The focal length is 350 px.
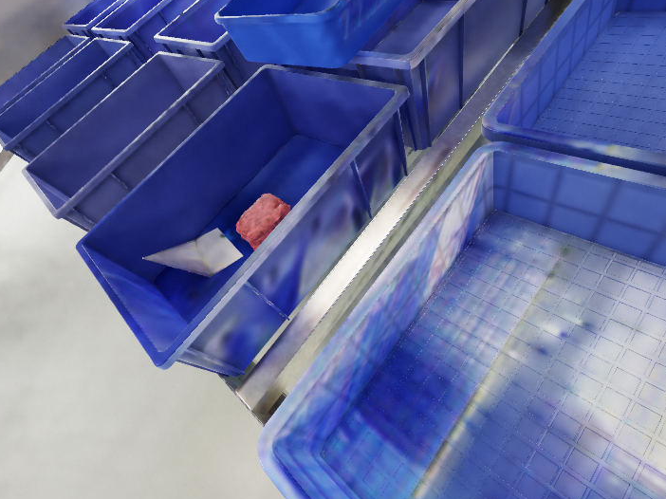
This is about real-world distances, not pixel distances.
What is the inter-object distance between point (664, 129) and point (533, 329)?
0.359 m

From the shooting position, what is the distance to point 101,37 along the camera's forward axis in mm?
1302

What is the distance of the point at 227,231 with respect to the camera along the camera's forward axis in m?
0.705

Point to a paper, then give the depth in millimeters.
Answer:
[199, 260], 672 millimeters

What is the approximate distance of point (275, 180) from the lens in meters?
0.738

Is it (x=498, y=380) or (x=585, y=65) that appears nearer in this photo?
(x=498, y=380)

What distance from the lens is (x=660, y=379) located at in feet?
1.183

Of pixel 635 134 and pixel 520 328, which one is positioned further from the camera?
pixel 635 134

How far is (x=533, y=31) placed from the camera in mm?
684

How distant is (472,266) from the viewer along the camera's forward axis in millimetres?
491

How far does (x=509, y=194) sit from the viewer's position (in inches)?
19.16

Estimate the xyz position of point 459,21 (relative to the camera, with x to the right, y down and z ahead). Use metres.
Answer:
(0.194, -0.350, 0.543)

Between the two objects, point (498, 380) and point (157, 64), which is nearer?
point (498, 380)

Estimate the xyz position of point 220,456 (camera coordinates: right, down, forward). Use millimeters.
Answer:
(-300, 552, 909)

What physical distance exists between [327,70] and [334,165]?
0.269m

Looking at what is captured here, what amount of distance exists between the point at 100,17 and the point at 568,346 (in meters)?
1.853

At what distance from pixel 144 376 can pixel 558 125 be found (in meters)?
1.310

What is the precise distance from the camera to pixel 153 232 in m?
0.661
